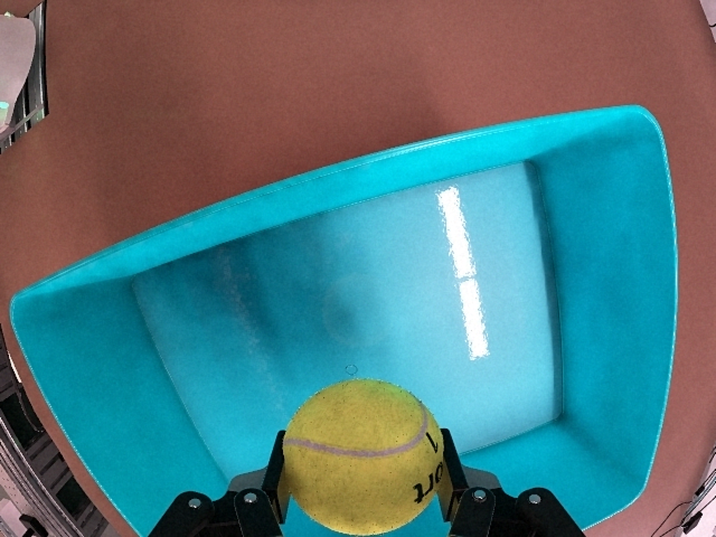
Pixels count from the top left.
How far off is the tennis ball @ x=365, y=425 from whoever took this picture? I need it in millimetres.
Its depth is about 113 mm.

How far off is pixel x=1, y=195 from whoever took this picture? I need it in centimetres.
Looks like 30.6 cm.

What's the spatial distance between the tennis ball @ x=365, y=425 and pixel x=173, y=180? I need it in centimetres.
Straight line: 30.4 cm.

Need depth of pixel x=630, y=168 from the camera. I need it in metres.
0.129 m, roughly.

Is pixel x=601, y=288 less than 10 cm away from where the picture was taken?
No.

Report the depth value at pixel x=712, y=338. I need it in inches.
14.1 in from the camera.

